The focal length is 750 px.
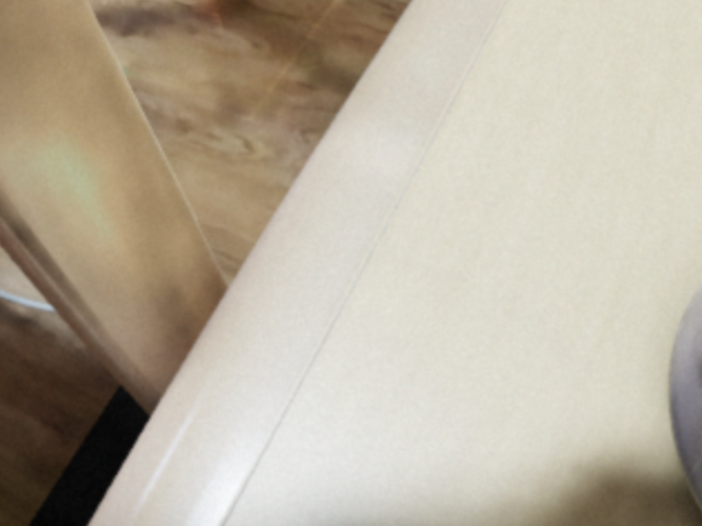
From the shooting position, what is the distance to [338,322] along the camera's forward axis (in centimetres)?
13.8

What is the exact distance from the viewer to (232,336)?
5.41 inches

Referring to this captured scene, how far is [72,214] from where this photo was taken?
0.108m

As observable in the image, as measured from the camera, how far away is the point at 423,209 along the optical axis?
0.149 m

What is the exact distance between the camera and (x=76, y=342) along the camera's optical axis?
0.947 m

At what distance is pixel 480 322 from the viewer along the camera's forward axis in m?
0.139

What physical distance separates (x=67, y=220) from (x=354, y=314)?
5.6cm

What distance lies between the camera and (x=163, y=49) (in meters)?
1.180

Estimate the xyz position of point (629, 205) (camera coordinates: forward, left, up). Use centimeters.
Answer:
(15.1, -5.9, 1.3)

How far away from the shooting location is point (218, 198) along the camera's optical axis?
1.051m

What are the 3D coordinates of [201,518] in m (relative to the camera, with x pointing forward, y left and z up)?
(0.121, 0.026, -0.044)

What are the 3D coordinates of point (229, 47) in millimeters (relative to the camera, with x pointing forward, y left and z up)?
(1182, 196, 355)

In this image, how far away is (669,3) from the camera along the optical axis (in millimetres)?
181
